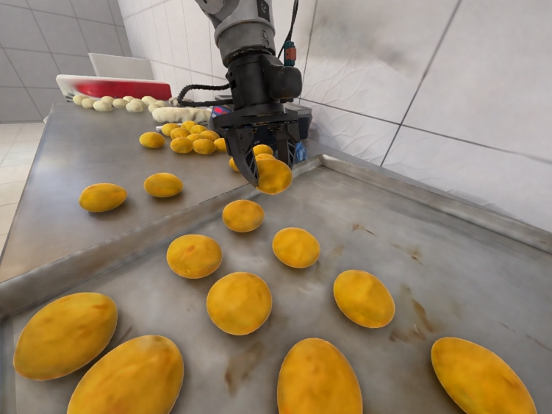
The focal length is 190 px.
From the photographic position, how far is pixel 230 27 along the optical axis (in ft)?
0.73

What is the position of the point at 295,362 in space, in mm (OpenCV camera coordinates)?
(17, 136, 163)

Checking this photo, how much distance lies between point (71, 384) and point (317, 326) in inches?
9.11

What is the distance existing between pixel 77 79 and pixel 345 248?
1931mm

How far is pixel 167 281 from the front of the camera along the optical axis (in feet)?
0.80

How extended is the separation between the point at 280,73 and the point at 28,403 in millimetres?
378

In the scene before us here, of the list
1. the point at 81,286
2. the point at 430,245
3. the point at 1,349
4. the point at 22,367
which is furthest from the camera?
the point at 430,245

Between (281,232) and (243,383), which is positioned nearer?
(243,383)

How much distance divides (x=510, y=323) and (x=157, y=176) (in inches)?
23.83

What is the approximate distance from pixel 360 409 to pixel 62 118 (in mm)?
1226

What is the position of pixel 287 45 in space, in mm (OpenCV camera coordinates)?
(13, -178, 209)

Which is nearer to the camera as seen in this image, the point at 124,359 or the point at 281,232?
the point at 124,359

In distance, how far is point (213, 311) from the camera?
19.1cm

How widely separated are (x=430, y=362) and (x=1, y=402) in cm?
38.5

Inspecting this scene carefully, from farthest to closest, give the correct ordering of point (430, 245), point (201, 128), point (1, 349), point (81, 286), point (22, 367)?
point (201, 128) → point (430, 245) → point (81, 286) → point (1, 349) → point (22, 367)

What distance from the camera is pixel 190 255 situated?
0.770 ft

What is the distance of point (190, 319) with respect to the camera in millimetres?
209

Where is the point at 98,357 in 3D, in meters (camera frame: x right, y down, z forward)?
(-0.167, 0.142, 0.175)

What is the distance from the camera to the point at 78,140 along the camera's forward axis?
598mm

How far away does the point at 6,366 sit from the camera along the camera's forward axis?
16.3 centimetres

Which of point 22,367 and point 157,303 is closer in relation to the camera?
point 22,367

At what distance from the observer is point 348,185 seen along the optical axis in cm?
52.3

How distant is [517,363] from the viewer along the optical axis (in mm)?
208
